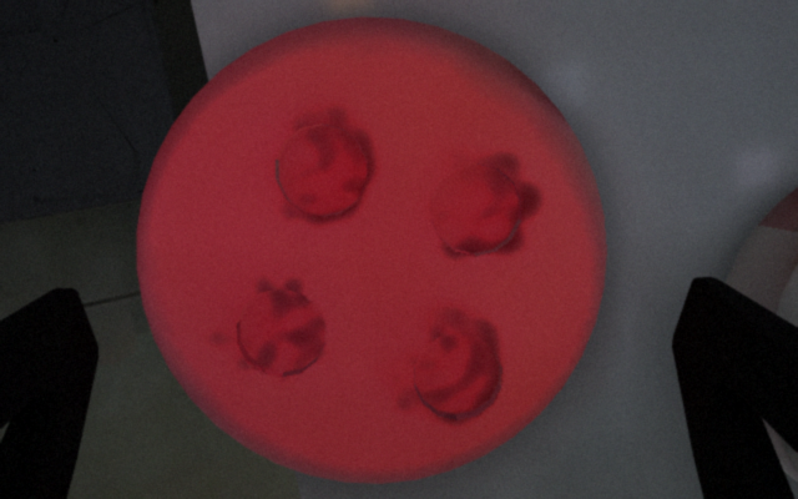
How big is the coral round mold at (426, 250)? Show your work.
Real size ≈ 7.7 cm
Endpoints: (137, 250), (607, 250)
Apparent size = 607 - 137 = 470 px
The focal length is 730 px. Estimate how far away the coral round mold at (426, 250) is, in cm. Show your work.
Depth = focal length × real size / apparent size = 730 × 7.7 / 470 = 12.0 cm
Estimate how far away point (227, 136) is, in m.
0.117
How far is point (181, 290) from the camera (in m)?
0.120
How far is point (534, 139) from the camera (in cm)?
11.8
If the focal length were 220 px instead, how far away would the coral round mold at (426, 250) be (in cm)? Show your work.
Depth = focal length × real size / apparent size = 220 × 7.7 / 470 = 3.6 cm
